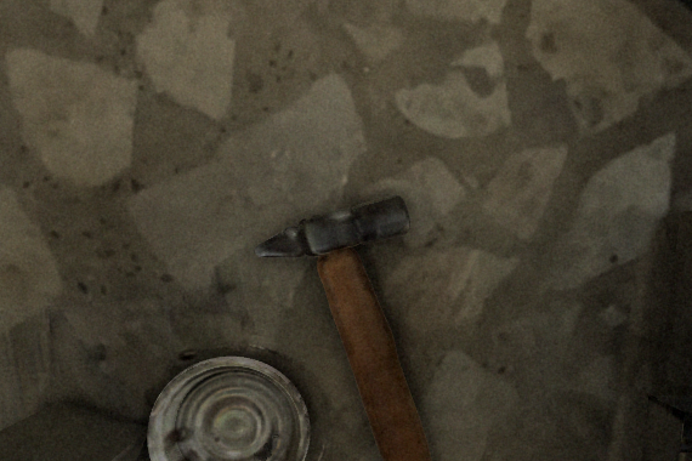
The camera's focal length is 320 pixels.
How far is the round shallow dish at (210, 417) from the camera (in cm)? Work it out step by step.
True size ≈ 12.6 cm
Opposite edges: (146, 433), (310, 433)
Size in the image = 310 − 146 = 164 px
Depth = focal length × true size ÷ size in the image = 320 × 12.6 ÷ 164 = 24.6 cm
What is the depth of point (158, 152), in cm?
25.1
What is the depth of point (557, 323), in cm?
28.7
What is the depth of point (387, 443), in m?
0.244
